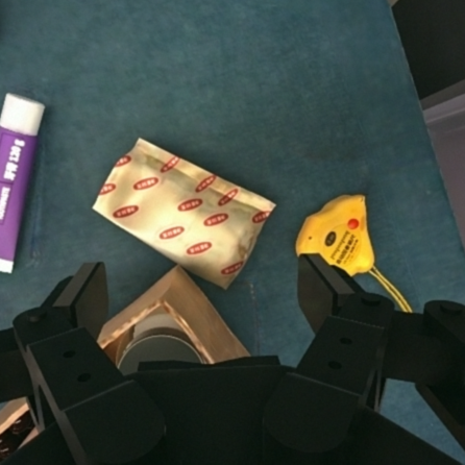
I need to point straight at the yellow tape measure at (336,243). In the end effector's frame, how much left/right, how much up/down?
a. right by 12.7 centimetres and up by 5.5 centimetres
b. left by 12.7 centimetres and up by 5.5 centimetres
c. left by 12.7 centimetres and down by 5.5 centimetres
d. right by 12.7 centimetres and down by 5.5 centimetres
d
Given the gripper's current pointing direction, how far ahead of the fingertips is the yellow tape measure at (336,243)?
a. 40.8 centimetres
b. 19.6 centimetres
b
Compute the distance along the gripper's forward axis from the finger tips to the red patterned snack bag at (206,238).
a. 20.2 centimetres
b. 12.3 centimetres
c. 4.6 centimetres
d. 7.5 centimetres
a
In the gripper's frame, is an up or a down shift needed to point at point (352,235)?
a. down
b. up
a
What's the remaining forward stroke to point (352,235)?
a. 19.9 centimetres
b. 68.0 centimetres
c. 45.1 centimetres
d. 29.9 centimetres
a
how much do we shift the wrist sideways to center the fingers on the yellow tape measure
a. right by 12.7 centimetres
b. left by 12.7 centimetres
a
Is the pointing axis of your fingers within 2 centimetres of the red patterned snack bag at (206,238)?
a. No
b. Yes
a
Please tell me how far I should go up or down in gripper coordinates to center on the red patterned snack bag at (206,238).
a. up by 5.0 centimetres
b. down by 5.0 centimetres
b
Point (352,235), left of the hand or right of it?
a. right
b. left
a
